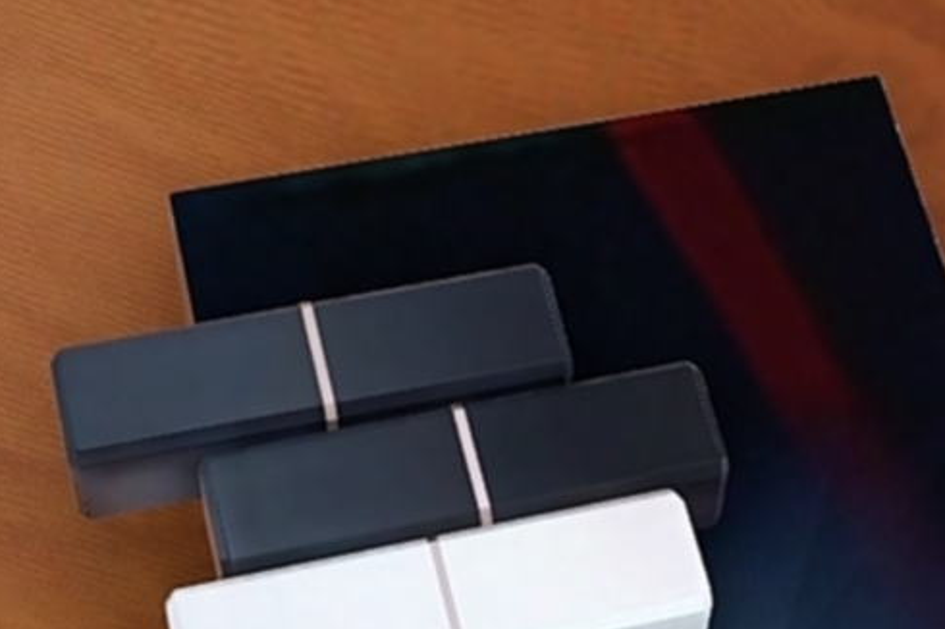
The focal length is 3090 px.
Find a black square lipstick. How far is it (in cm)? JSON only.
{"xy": [500, 475], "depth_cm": 45.3}
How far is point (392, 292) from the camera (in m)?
0.467
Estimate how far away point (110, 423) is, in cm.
45.0
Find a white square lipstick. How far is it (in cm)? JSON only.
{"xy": [407, 624], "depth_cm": 43.9}
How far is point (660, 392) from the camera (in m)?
0.463
